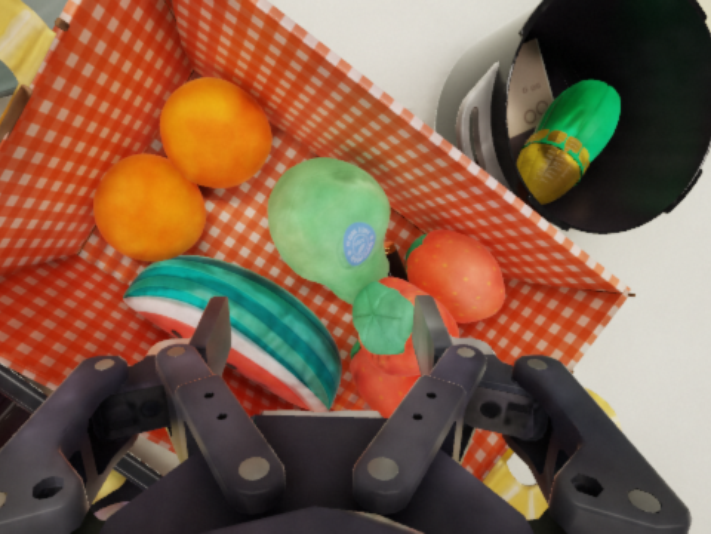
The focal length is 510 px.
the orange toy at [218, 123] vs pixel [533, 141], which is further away pixel [533, 141]
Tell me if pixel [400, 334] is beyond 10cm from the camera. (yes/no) yes
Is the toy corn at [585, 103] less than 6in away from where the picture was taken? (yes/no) no
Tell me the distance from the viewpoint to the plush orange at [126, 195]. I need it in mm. 244mm
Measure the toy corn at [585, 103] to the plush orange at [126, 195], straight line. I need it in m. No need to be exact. 0.24m
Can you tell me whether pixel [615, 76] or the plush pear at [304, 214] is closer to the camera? the plush pear at [304, 214]
